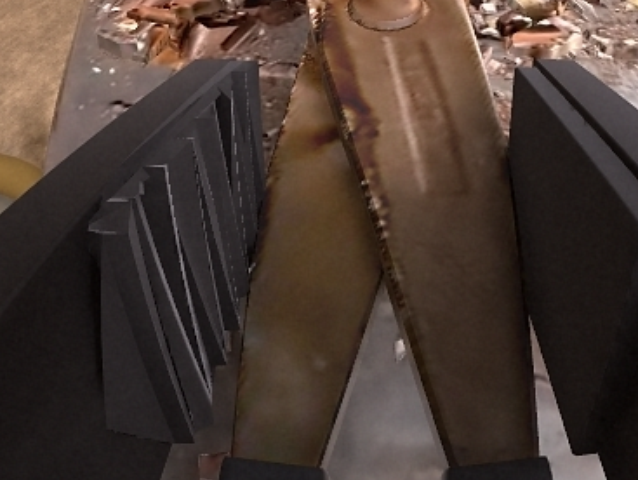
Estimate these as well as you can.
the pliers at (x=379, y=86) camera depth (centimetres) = 8.7
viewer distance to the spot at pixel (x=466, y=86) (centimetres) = 8.5
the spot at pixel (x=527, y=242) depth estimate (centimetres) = 6.8
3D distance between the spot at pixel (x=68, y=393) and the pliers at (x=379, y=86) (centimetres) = 6.8
